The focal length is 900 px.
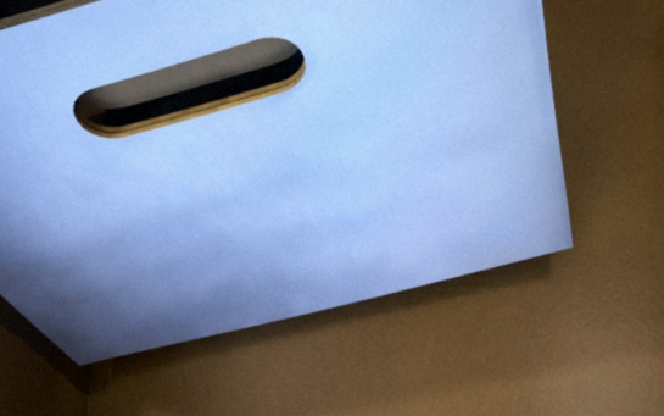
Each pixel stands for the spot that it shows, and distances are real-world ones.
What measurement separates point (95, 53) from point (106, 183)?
8.4cm

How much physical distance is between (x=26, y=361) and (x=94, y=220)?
0.461ft

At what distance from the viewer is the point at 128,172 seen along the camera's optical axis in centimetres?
43.0

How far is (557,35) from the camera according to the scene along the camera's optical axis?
661 millimetres

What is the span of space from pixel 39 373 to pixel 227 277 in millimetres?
146

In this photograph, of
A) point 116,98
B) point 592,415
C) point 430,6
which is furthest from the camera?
point 592,415

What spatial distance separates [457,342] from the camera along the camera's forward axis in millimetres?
554

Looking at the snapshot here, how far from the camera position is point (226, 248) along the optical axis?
19.11 inches

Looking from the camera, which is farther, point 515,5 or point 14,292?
point 14,292

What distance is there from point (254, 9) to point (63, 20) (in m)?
0.075

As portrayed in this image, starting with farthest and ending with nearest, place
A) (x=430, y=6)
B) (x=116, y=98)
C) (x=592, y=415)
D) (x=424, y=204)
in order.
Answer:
(x=592, y=415) → (x=424, y=204) → (x=116, y=98) → (x=430, y=6)

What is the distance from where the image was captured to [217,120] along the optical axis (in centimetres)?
40.8

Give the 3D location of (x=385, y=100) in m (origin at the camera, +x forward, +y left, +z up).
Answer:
(0.410, -0.025, 0.049)

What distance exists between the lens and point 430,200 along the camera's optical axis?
47.1 cm

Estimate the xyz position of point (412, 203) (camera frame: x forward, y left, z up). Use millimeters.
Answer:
(471, -42, 3)

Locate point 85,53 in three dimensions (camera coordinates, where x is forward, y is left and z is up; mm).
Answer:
(370, 101, 64)

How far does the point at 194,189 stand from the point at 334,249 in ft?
0.303

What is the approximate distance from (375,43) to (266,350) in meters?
0.257

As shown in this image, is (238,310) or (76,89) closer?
(76,89)

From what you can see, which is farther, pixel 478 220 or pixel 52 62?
pixel 478 220

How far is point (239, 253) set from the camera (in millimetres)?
490

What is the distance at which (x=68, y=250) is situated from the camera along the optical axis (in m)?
0.477

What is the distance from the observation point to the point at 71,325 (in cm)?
53.5
